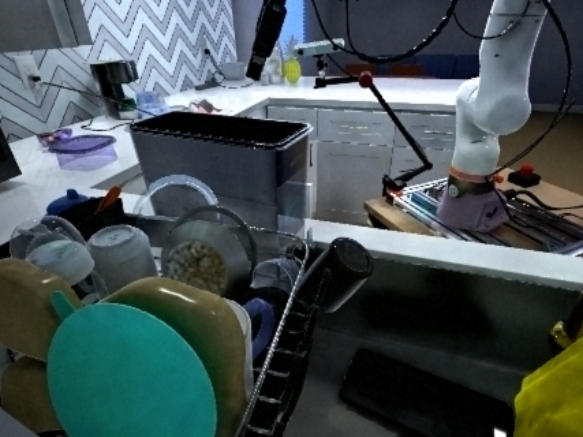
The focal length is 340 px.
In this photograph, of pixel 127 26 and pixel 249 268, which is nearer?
pixel 249 268

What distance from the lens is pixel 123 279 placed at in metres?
0.43

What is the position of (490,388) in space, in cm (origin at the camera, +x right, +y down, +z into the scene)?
(39.0, 33.2, 65.3)

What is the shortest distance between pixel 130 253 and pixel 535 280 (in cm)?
65.2

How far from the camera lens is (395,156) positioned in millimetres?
2000

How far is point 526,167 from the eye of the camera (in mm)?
1272

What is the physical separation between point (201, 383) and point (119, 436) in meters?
0.09

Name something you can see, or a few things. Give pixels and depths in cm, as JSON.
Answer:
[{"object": "black dish rack", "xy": [272, 383], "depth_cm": 41.1}, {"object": "teal green plate", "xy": [116, 366], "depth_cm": 24.9}]

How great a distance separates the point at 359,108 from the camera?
1.95m

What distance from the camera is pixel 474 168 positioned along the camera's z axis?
88.6 centimetres

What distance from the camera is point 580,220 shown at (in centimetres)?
105.9

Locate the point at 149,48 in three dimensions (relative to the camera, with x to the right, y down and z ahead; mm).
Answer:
(-828, -994, 1985)

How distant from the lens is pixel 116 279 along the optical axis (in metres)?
0.43

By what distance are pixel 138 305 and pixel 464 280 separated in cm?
57.6

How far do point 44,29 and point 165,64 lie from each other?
2.05 meters

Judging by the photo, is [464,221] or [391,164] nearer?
[464,221]

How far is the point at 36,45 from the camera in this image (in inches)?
12.45

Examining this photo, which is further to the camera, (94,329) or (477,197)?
(477,197)
